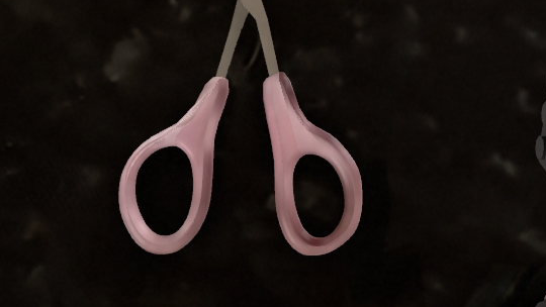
Determine the distance from the pink scissors located at (291,133) to the spot at (200,229). Write numbers in words. thirty-one millimetres
Camera distance of the pink scissors located at (291,133)? Write numbers in words. one hundred seventy-seven millimetres
how far is the spot at (274,295) from the spot at (282,207) in real life
Write numbers in words. twenty-one millimetres
What distance separates the spot at (5,135) from the camera? Write numbers in words. one hundred eighty-two millimetres
What's the range from the camera to the spot at (282,207)? Write numbers in words. one hundred seventy-five millimetres
distance from the spot at (5,135) to the spot at (265,31)? Write numbers in words. sixty-five millimetres
